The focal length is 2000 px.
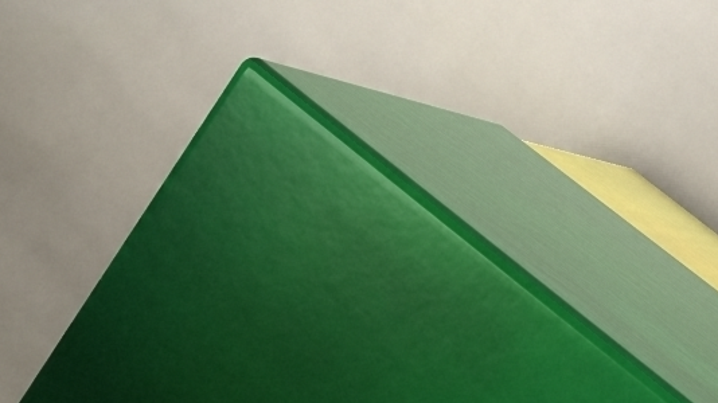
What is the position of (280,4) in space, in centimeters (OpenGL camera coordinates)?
(-1.0, 2.5, -25.3)

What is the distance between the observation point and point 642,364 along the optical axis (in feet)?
0.419

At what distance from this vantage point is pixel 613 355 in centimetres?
12.8

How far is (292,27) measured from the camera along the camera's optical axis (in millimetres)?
252

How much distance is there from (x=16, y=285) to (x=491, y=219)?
0.457 ft

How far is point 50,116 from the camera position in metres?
0.267

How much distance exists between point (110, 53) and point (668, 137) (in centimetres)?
7.7

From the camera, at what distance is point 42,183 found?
267mm

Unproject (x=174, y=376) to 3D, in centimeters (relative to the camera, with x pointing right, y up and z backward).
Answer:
(-1.3, -1.2, -14.1)

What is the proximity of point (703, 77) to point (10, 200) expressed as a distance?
9.6 centimetres

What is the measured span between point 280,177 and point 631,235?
45 millimetres

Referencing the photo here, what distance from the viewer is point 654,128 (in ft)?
0.761

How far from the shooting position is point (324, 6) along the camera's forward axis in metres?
0.251

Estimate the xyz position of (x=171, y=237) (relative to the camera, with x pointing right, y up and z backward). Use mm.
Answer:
(-13, -3, -142)

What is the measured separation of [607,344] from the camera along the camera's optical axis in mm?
128

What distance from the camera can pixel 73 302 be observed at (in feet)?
0.865
